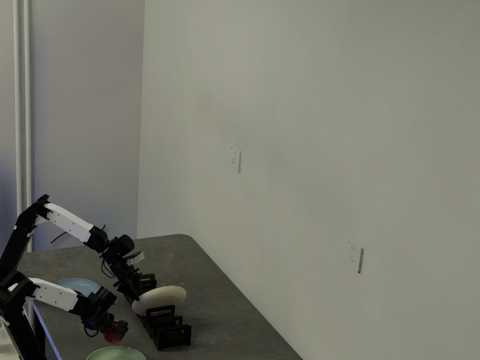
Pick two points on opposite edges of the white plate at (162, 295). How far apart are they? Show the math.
Actual span ≈ 19.5 cm
Opposite edges: (132, 307), (186, 293)
Span in pixels = sqrt((186 - 132)^2 + (307 - 293)^2) = 56 px
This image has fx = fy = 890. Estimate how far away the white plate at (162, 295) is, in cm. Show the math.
Depth = focal length * actual span / span in pixels = 890 * 19.5 / 56 = 309.9 cm
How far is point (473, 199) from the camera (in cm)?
215.1
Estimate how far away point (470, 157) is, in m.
2.147
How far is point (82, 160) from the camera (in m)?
4.286
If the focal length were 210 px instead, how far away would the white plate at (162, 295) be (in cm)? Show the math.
Depth = focal length * actual span / span in pixels = 210 * 19.5 / 56 = 73.1 cm
